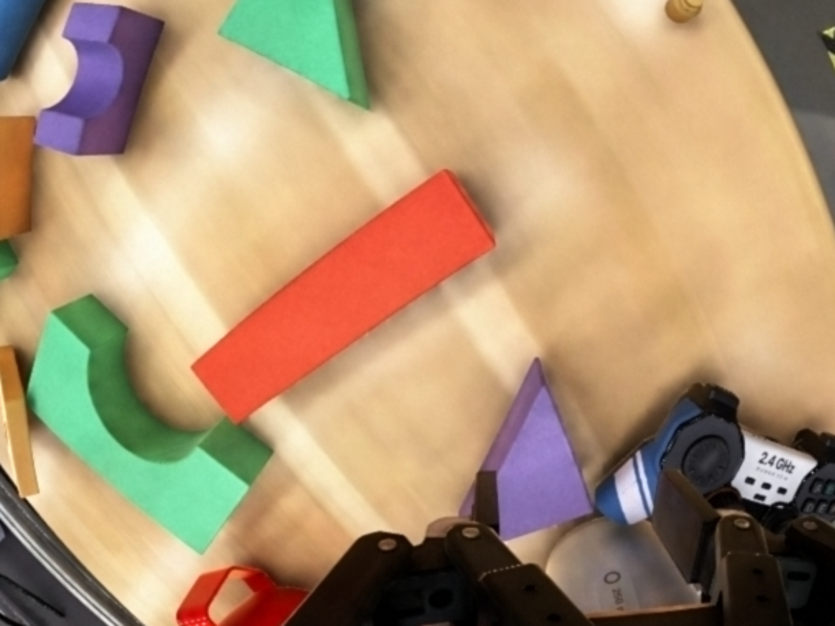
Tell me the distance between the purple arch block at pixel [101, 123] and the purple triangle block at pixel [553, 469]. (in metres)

0.281 meters

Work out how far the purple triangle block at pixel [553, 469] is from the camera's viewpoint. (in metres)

0.231 meters

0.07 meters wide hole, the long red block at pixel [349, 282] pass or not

yes

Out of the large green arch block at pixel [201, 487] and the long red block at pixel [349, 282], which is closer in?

the long red block

